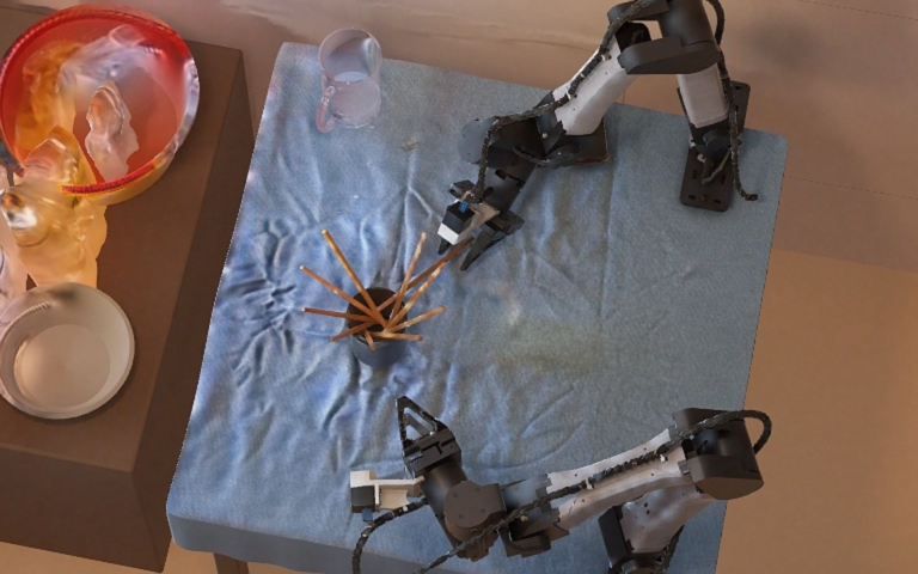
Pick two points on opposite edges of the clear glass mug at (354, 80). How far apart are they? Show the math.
Actual size ≈ 7.9 cm
Edges: (321, 80), (379, 80)
Size in pixels = 379 − 321 = 58 px
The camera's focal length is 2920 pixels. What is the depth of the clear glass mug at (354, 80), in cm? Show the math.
Depth = focal length × actual size / size in pixels = 2920 × 7.9 / 58 = 397.7 cm
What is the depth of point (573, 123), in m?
3.828
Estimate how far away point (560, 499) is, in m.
3.504
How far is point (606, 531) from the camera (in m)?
3.726
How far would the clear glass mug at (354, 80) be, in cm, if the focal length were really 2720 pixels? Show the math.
Depth = focal length × actual size / size in pixels = 2720 × 7.9 / 58 = 370.5 cm
